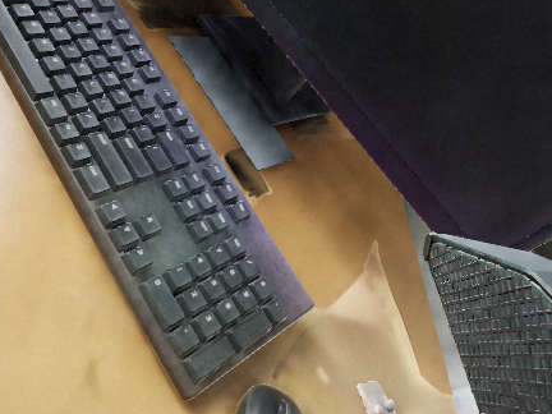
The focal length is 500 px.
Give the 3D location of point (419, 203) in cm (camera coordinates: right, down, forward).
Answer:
(11.3, -0.4, 41.5)

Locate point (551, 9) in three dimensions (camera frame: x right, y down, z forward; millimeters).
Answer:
(185, -135, 354)

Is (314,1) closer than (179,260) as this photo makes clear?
No

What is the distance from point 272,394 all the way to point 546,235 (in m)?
0.228

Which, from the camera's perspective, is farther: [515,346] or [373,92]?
[373,92]

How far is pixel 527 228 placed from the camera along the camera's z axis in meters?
0.393

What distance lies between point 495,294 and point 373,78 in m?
0.352

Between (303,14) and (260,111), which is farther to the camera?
(260,111)

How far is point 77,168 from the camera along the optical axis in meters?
0.338

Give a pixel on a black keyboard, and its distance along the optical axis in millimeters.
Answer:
[205,276], 357 millimeters

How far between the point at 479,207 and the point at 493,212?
0.010 m

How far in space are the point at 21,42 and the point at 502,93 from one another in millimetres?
361

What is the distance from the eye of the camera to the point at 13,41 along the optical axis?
349 mm

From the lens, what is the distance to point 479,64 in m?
0.377

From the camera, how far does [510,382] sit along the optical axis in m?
0.073

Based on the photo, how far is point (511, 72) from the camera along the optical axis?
0.371 meters

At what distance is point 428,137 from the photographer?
40.1 centimetres

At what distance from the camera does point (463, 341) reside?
86 mm
